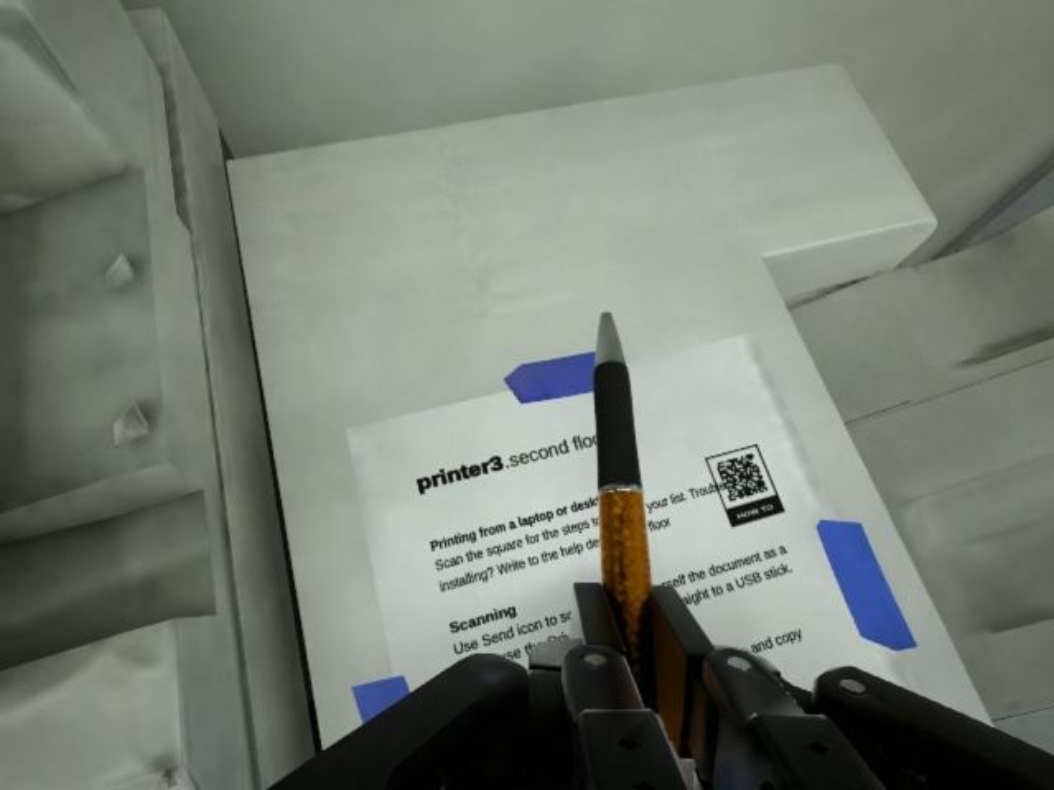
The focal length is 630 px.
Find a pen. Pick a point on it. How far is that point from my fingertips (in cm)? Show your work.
Where the fingertips would meet: at (620, 621), depth ≈ 16.1 cm
Pen: at (616, 506), depth ≈ 16.1 cm
Forward = object depth - fingertip depth = 16.1 - 16.1 = 0.0 cm
Right of the fingertips ≈ -0.1 cm
Down from the fingertips ≈ -3.0 cm
Total distance = sqrt(forward^2 + right^2 + down^2) = sqrt(0.0^2 + (-0.1)^2 + (-3.0)^2) = 3.0 cm
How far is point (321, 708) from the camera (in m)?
0.256
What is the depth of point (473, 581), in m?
0.278
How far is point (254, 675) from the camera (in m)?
0.250
